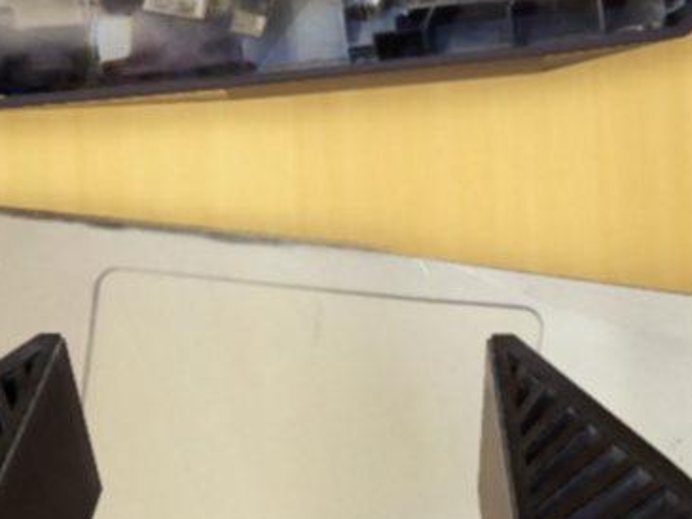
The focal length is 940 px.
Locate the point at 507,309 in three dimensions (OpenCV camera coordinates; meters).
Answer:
(0.039, 0.012, 0.228)

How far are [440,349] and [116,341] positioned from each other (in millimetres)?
79

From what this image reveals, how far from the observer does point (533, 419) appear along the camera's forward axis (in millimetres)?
103

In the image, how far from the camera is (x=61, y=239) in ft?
0.762

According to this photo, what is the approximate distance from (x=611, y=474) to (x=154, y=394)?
0.157m

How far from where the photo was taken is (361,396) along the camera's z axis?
0.230 metres

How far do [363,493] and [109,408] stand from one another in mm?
65

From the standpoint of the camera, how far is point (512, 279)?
22.8 cm

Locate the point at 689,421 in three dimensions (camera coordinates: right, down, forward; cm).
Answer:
(8.3, 3.9, 22.6)

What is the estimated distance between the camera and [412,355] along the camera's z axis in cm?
23.0

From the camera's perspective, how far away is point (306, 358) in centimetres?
23.1

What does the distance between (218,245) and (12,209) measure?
0.168 feet

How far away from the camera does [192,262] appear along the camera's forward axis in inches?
9.11

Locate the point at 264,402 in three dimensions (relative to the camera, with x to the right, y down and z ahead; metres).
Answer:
(-0.020, 0.035, 0.231)

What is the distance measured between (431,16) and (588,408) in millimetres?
152

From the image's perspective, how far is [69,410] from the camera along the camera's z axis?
0.115m

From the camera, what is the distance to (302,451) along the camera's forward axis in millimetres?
231

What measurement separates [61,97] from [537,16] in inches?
4.64
